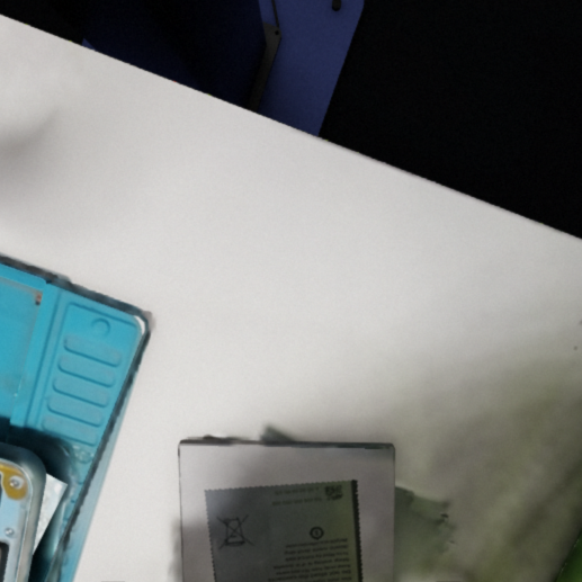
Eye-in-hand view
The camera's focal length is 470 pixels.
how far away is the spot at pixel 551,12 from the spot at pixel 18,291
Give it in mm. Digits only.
991
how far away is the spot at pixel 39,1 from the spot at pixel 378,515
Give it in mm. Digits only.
1019
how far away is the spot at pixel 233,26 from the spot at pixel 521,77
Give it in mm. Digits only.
535
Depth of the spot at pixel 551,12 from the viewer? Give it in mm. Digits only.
835
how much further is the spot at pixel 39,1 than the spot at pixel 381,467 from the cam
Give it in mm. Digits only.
725
